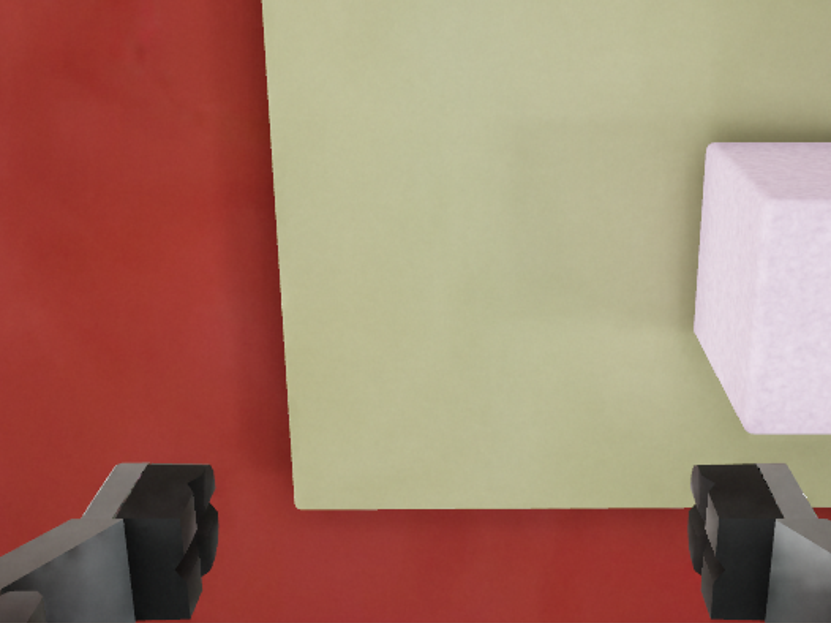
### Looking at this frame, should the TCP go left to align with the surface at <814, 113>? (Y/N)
N

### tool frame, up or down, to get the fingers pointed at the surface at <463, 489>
down

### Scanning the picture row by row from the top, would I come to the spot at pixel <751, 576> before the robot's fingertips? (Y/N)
N

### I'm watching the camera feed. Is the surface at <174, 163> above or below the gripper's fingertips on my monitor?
above

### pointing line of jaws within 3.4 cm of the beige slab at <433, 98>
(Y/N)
N

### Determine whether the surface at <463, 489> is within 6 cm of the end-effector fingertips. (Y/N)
N

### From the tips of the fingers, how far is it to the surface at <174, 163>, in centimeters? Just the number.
16.7

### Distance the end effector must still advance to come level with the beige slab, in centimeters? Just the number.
12.0

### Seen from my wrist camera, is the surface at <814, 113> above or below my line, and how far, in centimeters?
up 4.0

